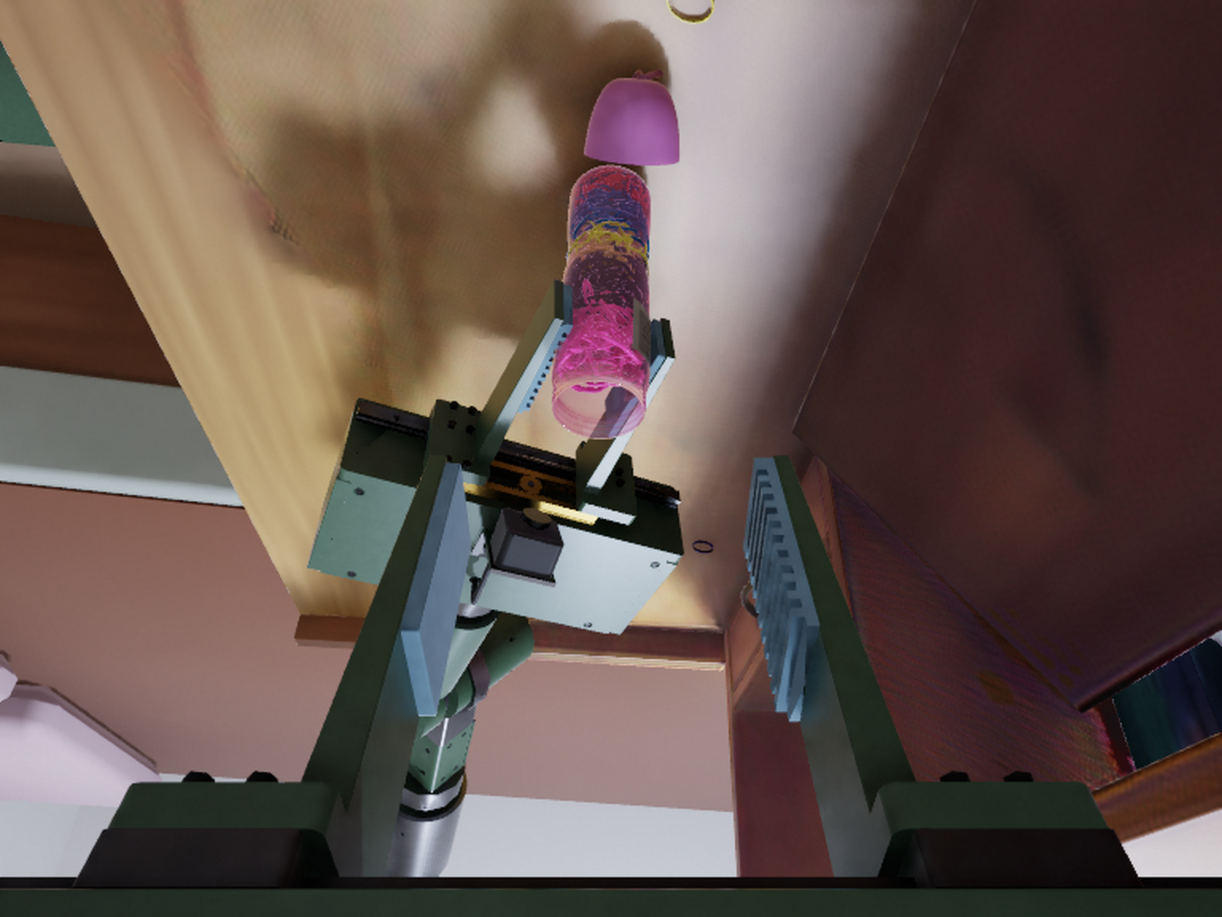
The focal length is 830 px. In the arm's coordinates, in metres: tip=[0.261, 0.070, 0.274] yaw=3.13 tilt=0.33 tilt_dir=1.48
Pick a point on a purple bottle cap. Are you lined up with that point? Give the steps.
Purple bottle cap: at (635, 120)
Going straight down, the gripper lands at: (625, 4)
Offset right in the image: about 0.005 m
Offset up in the image: about -0.027 m
Image right, in the arm's axes = (cos(yaw), sin(yaw)) = (cos(3.13), sin(3.13)) = (-1.000, 0.012)
Image up, in the arm's axes = (-sin(yaw), cos(yaw)) = (-0.012, -1.000)
Move = offset right * image right + offset up * image up = 0.005 * (-1.000, 0.012) + (-0.027) * (-0.012, -1.000) = (-0.005, 0.027) m
Goal = tip + move = (0.261, 0.070) + (-0.005, 0.027) = (0.256, 0.097) m
Distance to move = sqrt((-0.005)^2 + 0.027^2) = 0.027 m
Lined up (within 0.02 m)? 0.027 >= 0.02, so no
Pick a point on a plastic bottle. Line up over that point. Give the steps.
Plastic bottle: at (626, 301)
Going straight down, the gripper lands at: (625, 4)
Offset right in the image: about 0.003 m
Offset up in the image: about -0.065 m
Image right, in the arm's axes = (cos(yaw), sin(yaw)) = (cos(3.13), sin(3.13)) = (-1.000, 0.012)
Image up, in the arm's axes = (-sin(yaw), cos(yaw)) = (-0.012, -1.000)
Move = offset right * image right + offset up * image up = 0.003 * (-1.000, 0.012) + (-0.065) * (-0.012, -1.000) = (-0.002, 0.065) m
Goal = tip + move = (0.261, 0.070) + (-0.002, 0.065) = (0.259, 0.135) m
Distance to move = sqrt((-0.002)^2 + 0.065^2) = 0.065 m
Lined up before moving (within 0.02 m)? 0.065 >= 0.02, so no
